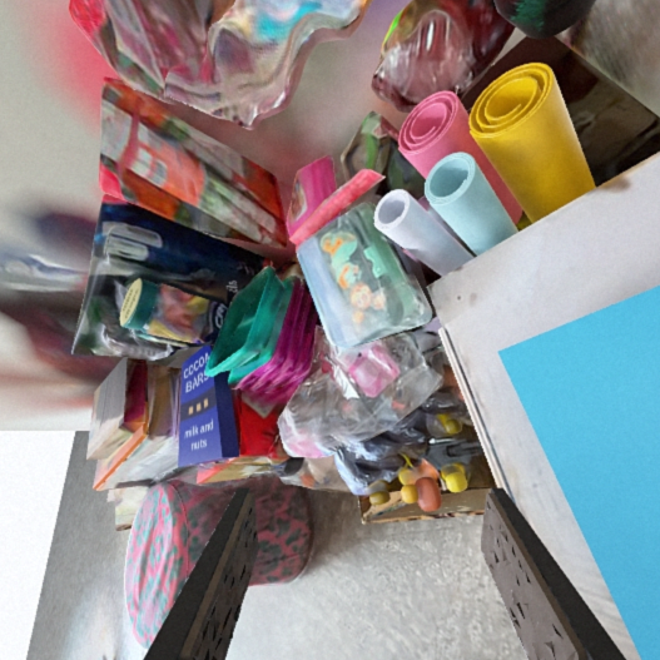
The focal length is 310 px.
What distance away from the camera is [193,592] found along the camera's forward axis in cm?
8.2

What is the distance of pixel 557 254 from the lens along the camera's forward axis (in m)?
0.246

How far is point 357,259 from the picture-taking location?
34.4cm

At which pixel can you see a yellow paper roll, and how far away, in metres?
(531, 138), 0.234 metres

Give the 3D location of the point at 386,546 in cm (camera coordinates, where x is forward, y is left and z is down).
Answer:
(78.9, -14.1, 52.3)

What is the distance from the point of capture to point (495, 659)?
0.595 meters

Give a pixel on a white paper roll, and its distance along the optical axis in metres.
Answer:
(432, 237), 0.308 metres

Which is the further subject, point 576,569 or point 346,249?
point 346,249

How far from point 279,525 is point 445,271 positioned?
0.854 m

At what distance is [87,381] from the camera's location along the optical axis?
1156 millimetres

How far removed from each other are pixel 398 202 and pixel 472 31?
18.0 cm

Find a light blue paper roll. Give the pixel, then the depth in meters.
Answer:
[461,192], 0.240 meters

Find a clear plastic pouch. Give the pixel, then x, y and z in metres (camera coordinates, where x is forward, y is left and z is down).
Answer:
(372,268), at (0.333, -0.047, -0.068)

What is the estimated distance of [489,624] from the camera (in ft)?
2.009

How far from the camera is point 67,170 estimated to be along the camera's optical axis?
517mm

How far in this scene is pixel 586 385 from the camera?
0.167 metres

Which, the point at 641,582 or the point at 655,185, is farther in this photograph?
the point at 655,185

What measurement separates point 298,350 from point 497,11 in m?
0.470

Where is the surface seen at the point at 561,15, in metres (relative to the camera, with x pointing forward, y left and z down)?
(0.241, -0.197, -0.268)

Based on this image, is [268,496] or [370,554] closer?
[370,554]

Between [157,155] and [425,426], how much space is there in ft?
1.830
